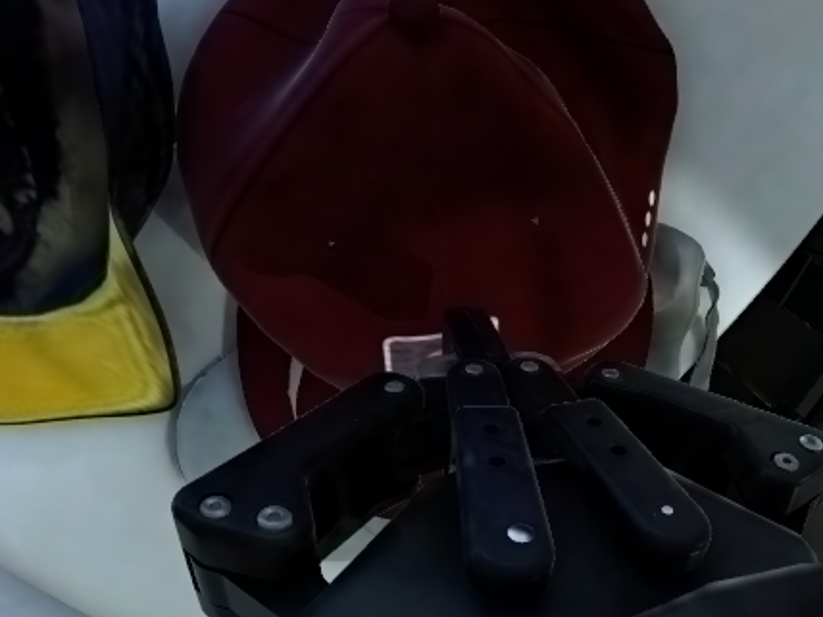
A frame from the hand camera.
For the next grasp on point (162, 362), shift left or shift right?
Left.
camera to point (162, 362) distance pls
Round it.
~9 in.
